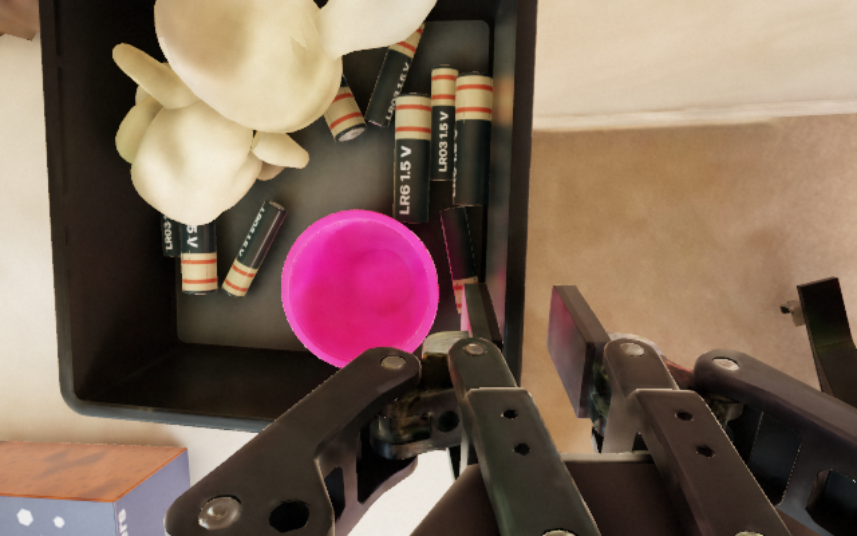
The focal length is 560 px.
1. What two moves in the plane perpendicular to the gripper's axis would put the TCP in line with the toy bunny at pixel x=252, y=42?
Move the gripper 0.078 m to the left and 0.077 m up.
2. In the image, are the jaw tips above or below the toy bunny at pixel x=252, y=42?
In the image, the jaw tips are below the toy bunny at pixel x=252, y=42.
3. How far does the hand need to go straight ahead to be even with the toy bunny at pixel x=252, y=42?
I'd say 0.025 m.
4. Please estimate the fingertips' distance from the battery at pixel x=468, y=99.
Distance is 0.087 m.
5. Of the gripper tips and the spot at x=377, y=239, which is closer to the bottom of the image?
The gripper tips are closer to the bottom edge than the spot at x=377, y=239.
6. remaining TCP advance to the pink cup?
Approximately 0.064 m.
